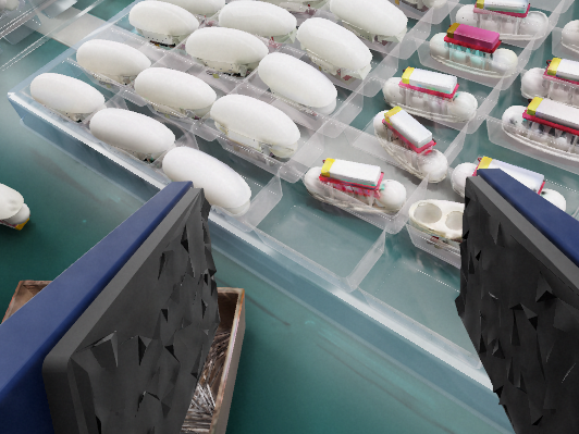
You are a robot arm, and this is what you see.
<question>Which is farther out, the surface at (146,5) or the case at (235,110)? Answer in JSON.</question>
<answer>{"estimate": "surface at (146,5)"}</answer>
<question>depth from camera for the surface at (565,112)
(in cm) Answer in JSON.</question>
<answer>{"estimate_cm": 28.2}</answer>
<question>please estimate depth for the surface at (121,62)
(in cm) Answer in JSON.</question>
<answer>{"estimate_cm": 37.6}</answer>
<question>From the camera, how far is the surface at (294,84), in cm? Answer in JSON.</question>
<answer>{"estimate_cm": 32.6}</answer>
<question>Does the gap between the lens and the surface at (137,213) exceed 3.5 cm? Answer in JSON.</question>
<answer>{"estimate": true}</answer>
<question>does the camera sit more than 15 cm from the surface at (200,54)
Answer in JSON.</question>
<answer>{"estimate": true}</answer>
